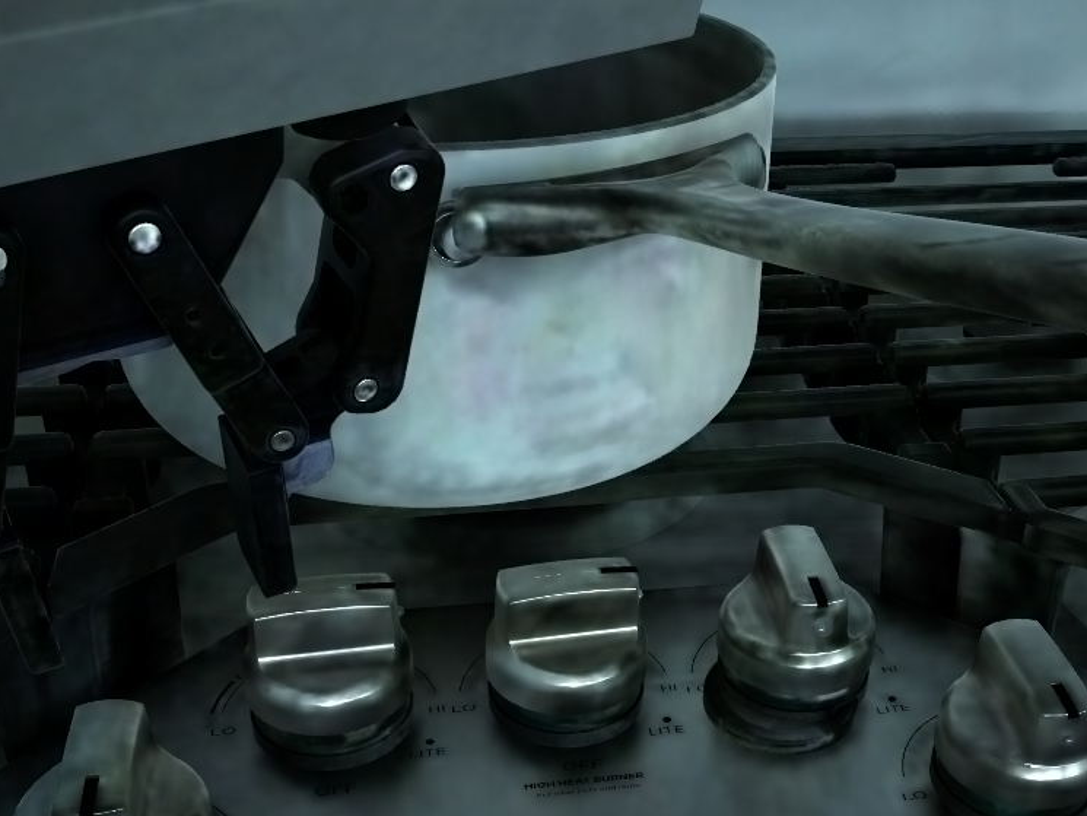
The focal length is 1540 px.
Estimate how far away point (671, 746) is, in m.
0.40
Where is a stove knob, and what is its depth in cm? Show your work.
Position in the image: (318, 664)
Edge pixels: (242, 664), (411, 647)
Size in pixels = √((411 - 242)² + (664 - 647)²) = 170 px
True size ≈ 4.2 cm
Depth = focal length · true size / size in pixels = 1540 · 4.2 / 170 = 38.0 cm
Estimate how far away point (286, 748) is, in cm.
38.8
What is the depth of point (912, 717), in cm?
41.6
